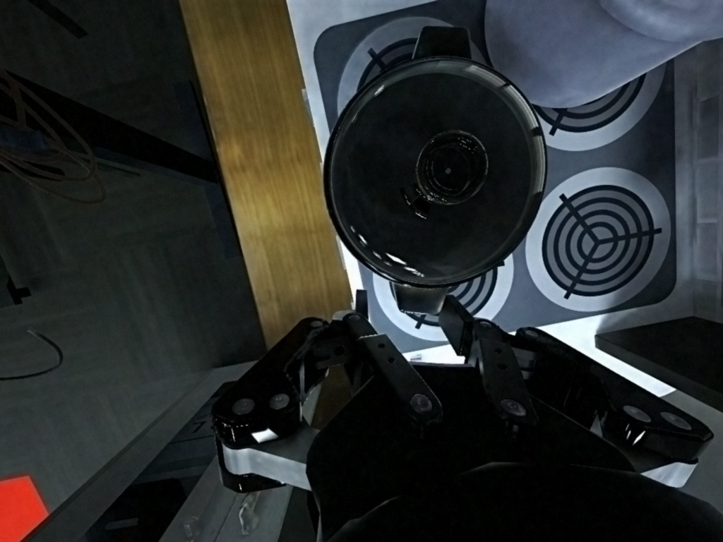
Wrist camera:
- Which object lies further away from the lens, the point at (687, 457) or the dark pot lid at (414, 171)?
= dark pot lid at (414, 171)
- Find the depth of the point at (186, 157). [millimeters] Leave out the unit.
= 770
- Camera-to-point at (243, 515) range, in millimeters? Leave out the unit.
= 438
